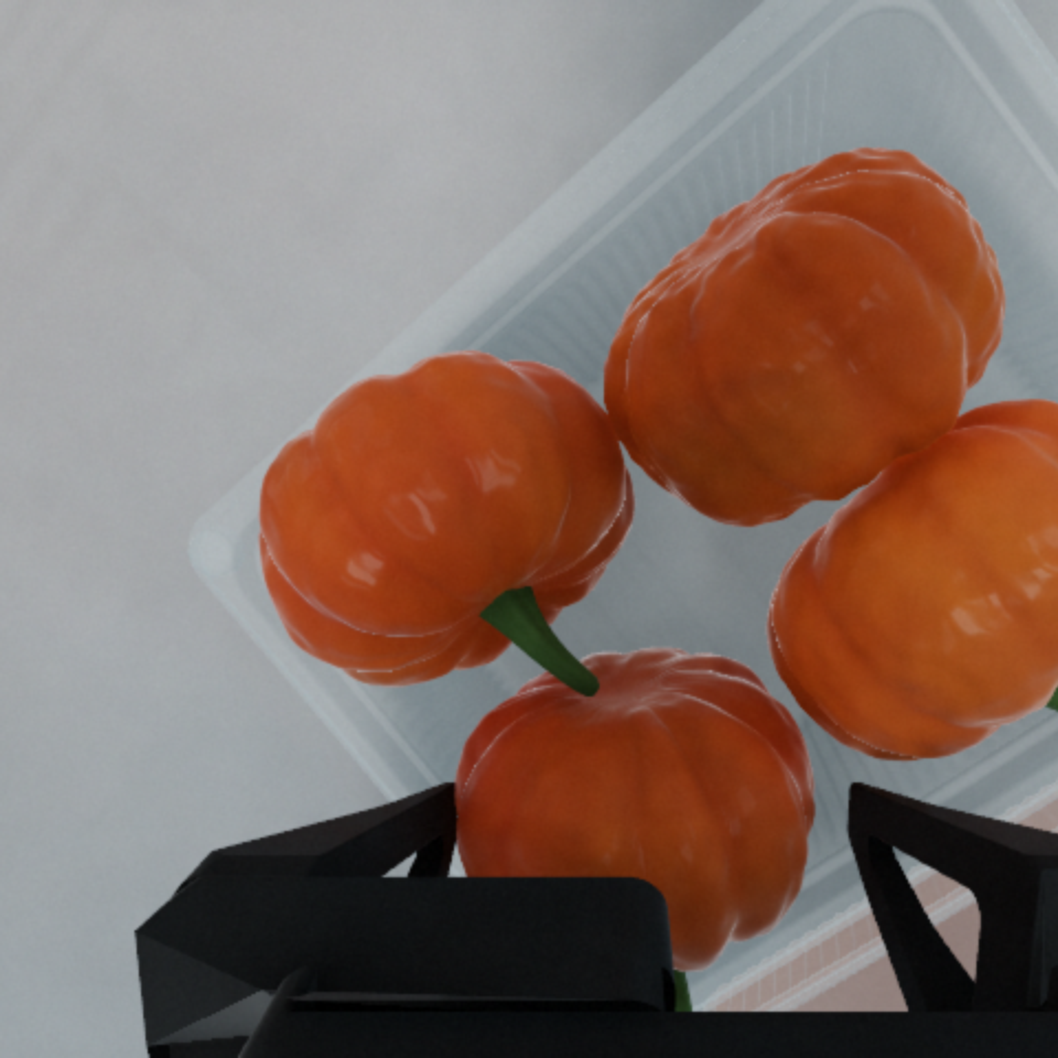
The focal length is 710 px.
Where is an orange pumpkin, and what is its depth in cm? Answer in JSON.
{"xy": [494, 503], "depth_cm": 13.9}
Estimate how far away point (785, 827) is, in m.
0.146
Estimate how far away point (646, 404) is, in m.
0.139
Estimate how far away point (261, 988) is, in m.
0.089
